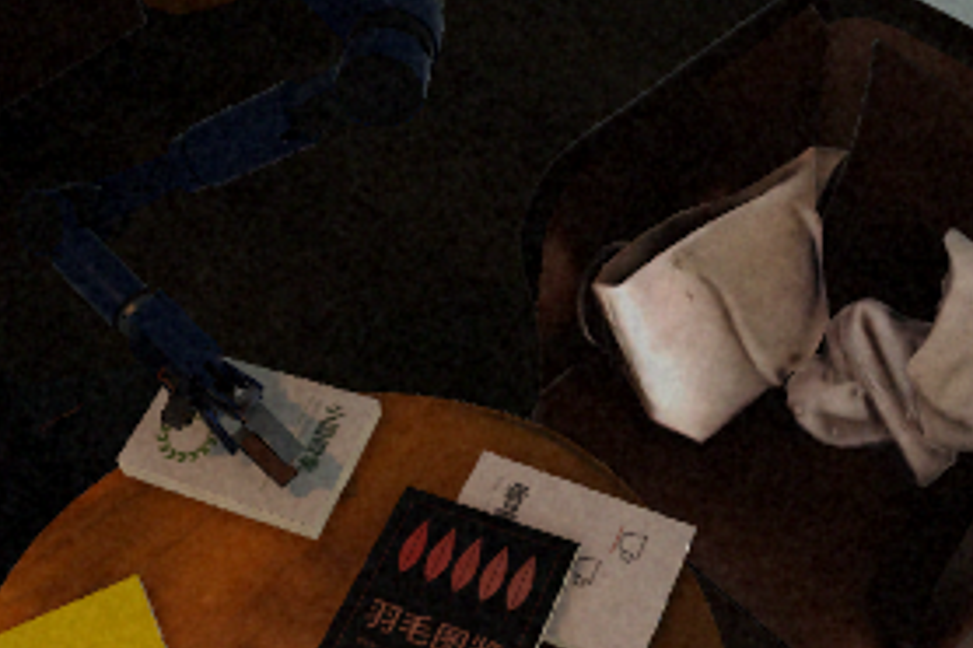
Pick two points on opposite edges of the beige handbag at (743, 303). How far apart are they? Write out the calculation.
Actual size ~ 26.4 cm
Opposite edges: (696, 206), (782, 385)
Size in pixels = sqrt((782 - 696)**2 + (385 - 206)**2) = 199 px
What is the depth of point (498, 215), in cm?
226.0
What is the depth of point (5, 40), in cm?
228.5
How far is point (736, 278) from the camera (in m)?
1.324
